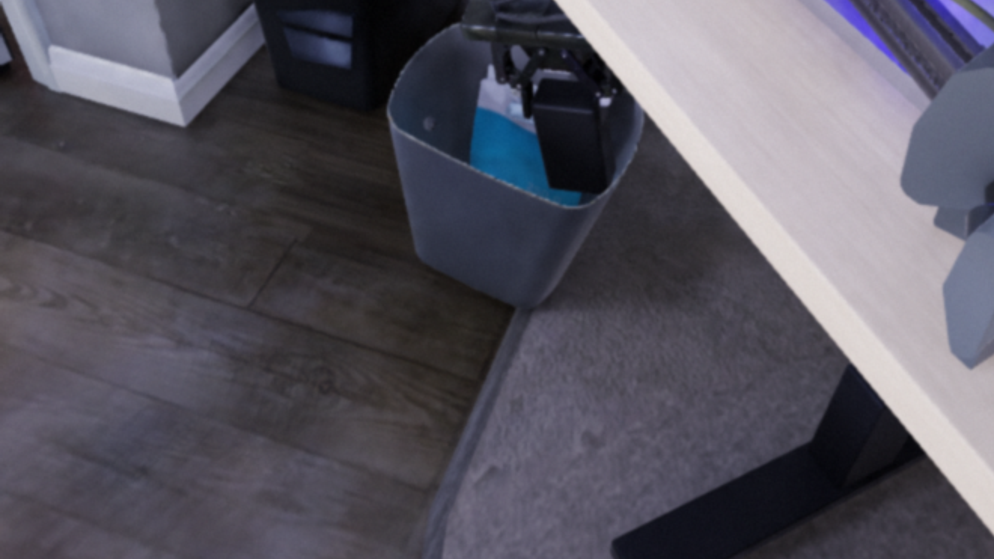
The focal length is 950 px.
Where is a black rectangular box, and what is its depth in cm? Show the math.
Location: (565, 121)
Edges: (537, 141), (611, 130)
Size in pixels = √((611 - 537)² + (141 - 130)²) = 75 px
Physical size ≈ 8.4 cm
Distance = focal length × physical size / size in pixels = 950 × 8.4 / 75 = 106.4 cm
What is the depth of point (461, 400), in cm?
118.3
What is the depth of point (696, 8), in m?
0.539
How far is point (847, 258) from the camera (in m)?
0.414
